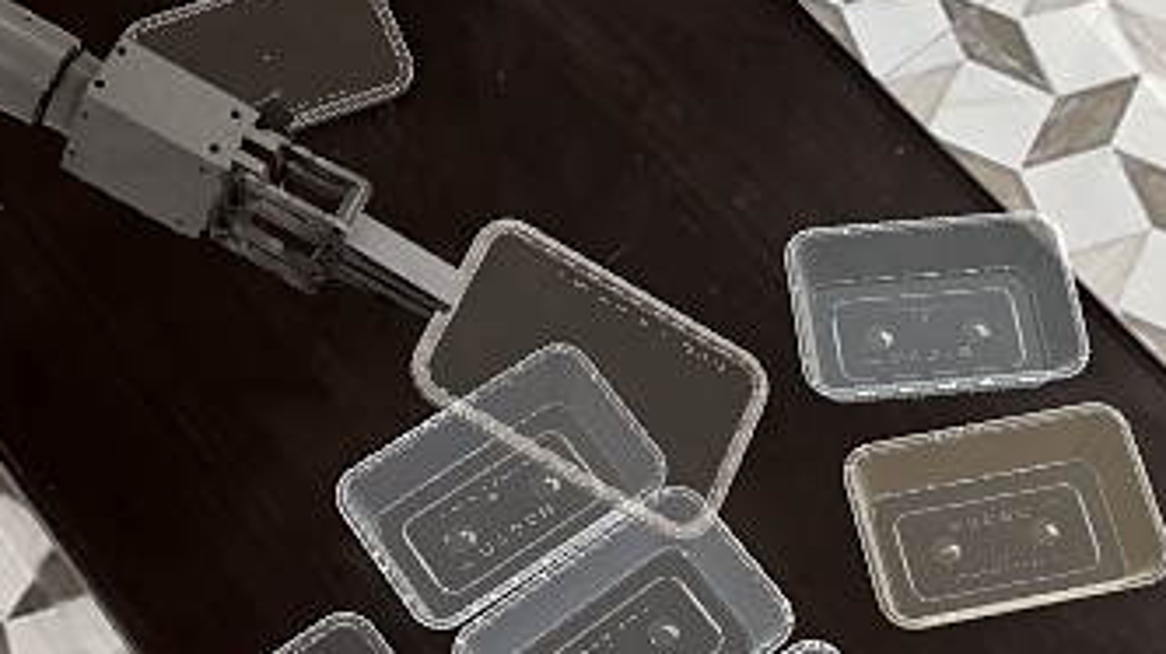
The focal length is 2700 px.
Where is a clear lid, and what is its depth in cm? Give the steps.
Location: (583, 417)
Opposite edges: (456, 301), (738, 464)
Apparent span = √((738 − 456)² + (464 − 301)²) = 326 px
Real span ≈ 16.8 cm
Depth = focal length × real span ÷ apparent span = 2700 × 16.8 ÷ 326 = 139.1 cm
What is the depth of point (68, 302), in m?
1.68
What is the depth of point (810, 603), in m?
1.57
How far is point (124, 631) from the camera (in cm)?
155.5
